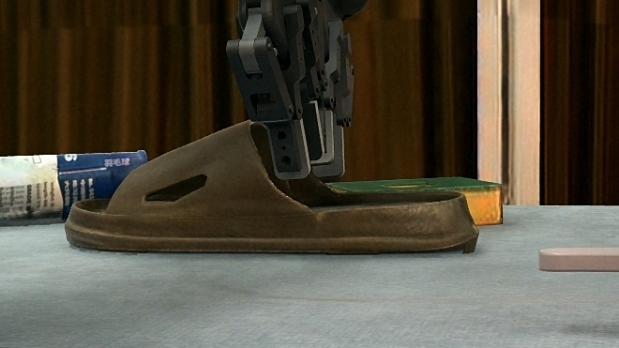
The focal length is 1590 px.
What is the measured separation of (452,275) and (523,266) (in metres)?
0.054

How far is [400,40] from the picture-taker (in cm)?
143.9

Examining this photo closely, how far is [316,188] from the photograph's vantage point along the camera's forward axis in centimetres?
111.9

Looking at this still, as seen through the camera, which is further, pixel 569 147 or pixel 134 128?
pixel 134 128

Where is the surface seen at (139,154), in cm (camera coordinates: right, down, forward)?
(-13.5, -1.6, 126.8)

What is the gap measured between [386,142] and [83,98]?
0.306 metres

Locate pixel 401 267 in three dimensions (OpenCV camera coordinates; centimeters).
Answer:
(5.6, 5.7, 97.0)

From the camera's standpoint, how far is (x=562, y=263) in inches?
29.09

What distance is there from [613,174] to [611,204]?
26mm

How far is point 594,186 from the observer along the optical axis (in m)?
1.432

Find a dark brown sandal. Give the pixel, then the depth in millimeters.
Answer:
[192, 183], 1144 millimeters

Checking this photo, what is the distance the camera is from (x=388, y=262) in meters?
0.996

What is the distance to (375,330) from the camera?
2.503 ft

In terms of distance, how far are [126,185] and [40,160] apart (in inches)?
7.61

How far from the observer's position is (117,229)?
105.9cm

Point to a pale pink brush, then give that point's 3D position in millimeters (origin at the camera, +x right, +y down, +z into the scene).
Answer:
(547, 257), at (111, 39, 742)

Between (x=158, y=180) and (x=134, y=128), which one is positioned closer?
(x=158, y=180)

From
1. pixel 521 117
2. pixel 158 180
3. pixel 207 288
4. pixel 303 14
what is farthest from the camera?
pixel 521 117

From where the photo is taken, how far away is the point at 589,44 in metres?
1.418
